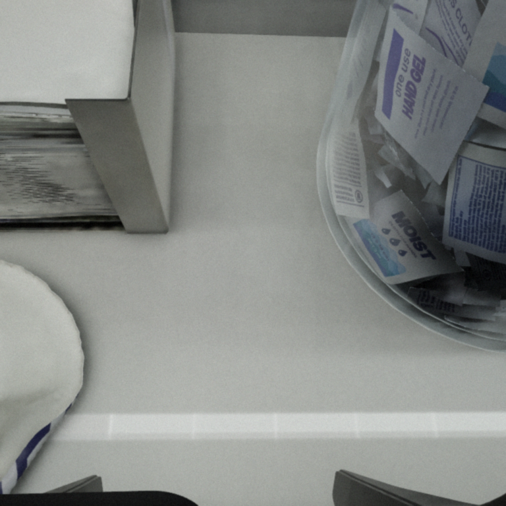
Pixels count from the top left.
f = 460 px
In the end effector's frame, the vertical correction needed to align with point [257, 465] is 2 in down.
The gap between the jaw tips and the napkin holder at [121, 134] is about 5 in.
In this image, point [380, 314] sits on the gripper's right.
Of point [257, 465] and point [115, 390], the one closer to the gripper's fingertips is point [257, 465].
